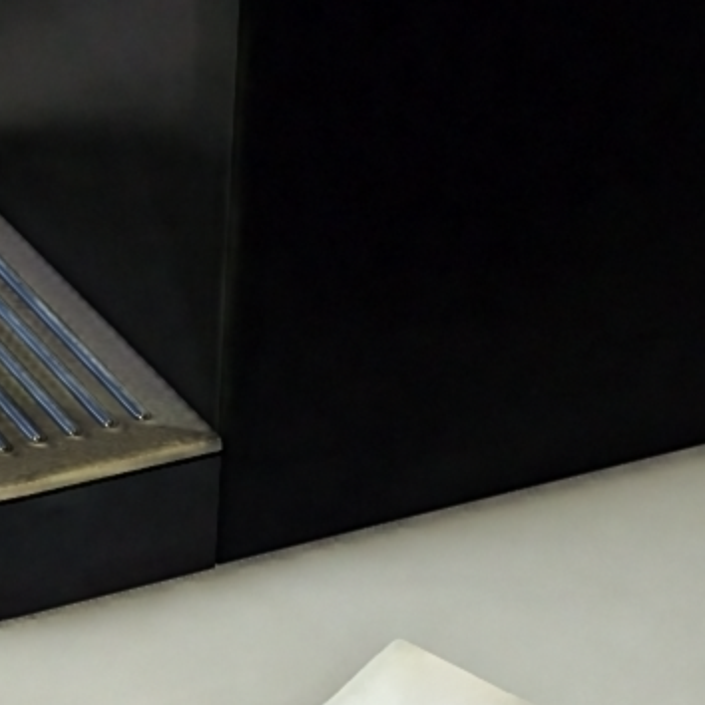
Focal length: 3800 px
What depth would a depth sensor at the camera report for the surface at (520,166)? Reply in plain English. The estimated depth of the surface at (520,166) from the camera is 103.3 cm.
What's the as-the-crow-flies distance from the surface at (520,166) to the surface at (582,355)? Reply in plain English. The direct distance between the surface at (520,166) and the surface at (582,355) works out to 7.1 cm.
Please determine how far apart the surface at (700,180) and the surface at (226,648) are. Reply in plain English. The direct distance between the surface at (700,180) and the surface at (226,648) works out to 19.1 cm.
Distance of the surface at (182,480) from the lens? Reply in plain English. From the lens, the surface at (182,480) is about 102.5 cm away.
is the camera less than 230 cm away from the surface at (582,355) Yes
quick q: the surface at (700,180) under 200 cm from the cam? Yes
Does the surface at (162,295) lie beyond 60 cm of the camera? Yes
How far does the camera sit from the surface at (226,648)? Reply in plain English. The surface at (226,648) appears at a camera distance of 101.5 cm.
